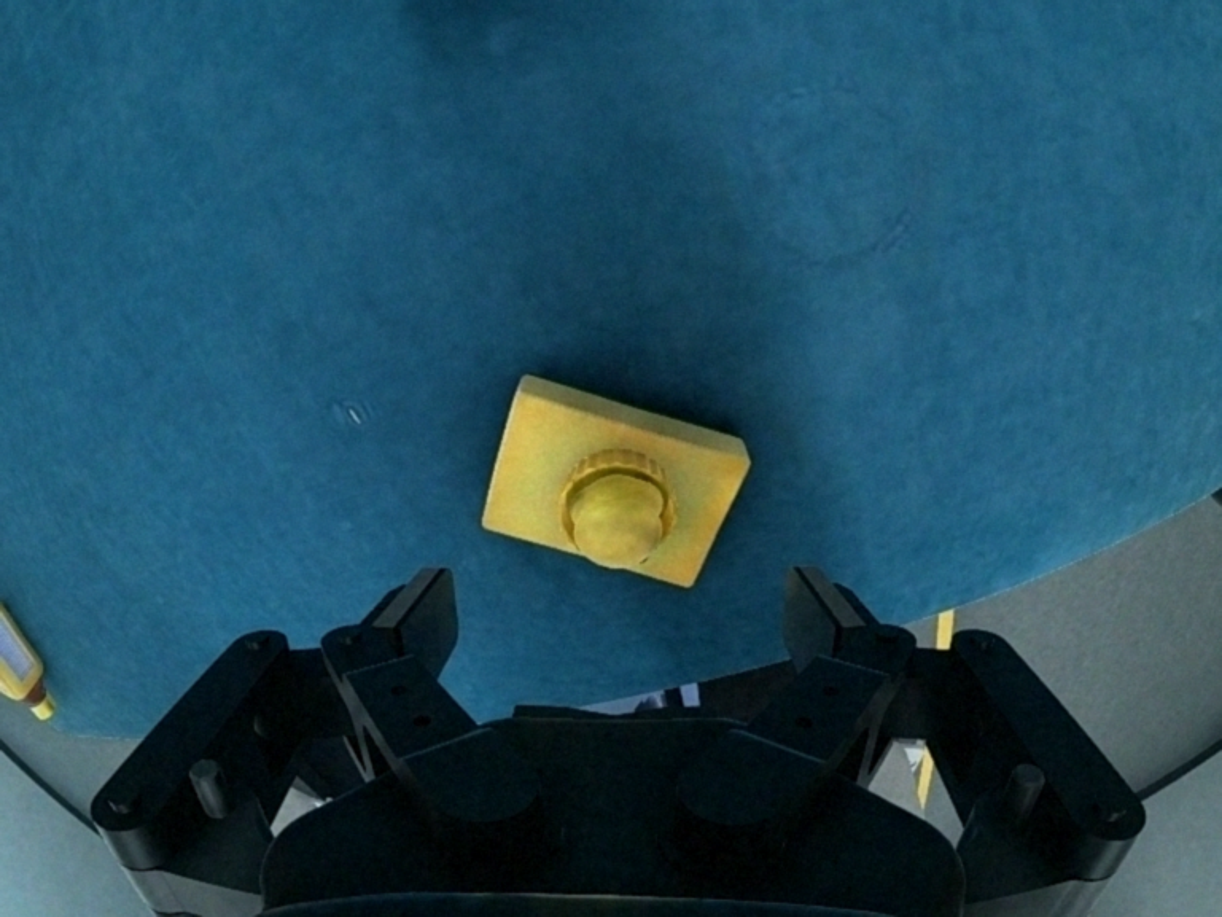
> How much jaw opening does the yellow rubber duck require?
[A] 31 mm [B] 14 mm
A
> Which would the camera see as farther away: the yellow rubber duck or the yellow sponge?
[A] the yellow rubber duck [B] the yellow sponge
B
